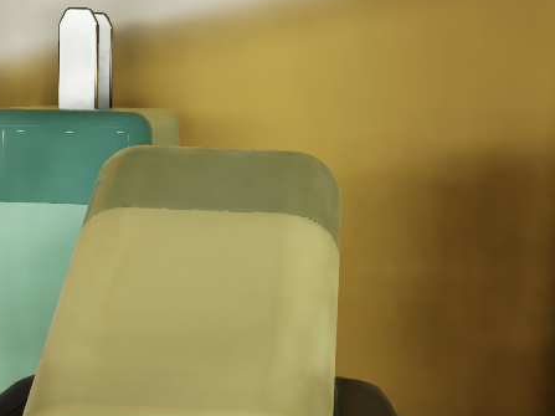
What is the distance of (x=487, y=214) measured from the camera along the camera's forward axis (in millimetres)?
238

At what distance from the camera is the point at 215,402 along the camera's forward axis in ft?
0.361

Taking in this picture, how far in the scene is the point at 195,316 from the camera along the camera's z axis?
0.119 meters

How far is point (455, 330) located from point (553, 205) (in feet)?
0.094

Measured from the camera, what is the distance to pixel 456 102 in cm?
23.7

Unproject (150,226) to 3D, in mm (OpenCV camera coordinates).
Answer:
(-12, 2, 130)

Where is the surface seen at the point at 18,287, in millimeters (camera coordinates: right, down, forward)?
(-39, 12, 202)

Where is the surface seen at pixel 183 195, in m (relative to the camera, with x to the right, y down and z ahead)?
(-0.009, -0.001, 0.135)

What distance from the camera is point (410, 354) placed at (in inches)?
9.50

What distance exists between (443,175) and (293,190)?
0.107 meters

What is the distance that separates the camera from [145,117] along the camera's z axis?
204mm

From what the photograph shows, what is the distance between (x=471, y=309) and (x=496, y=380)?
0.045ft

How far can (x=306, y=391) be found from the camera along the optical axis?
0.113m

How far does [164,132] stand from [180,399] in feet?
0.363

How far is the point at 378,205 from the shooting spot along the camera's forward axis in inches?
9.42

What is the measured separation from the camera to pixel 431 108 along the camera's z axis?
237mm
